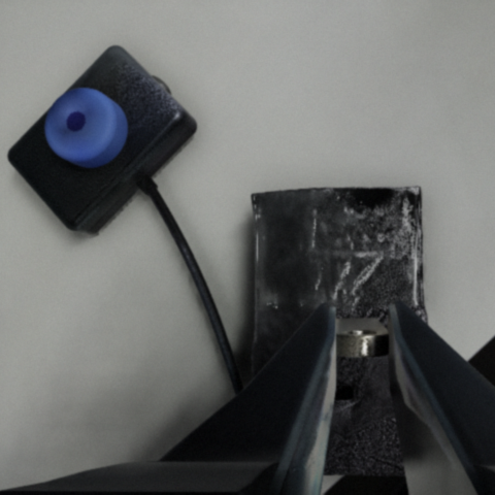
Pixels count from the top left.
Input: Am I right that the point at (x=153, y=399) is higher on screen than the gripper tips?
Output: no
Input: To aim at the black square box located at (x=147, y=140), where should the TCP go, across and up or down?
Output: left 3 inches, up 0 inches
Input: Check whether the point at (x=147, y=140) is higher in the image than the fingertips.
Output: yes
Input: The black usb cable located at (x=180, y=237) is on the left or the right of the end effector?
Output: left
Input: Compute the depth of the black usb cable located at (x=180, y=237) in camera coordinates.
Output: 10 inches
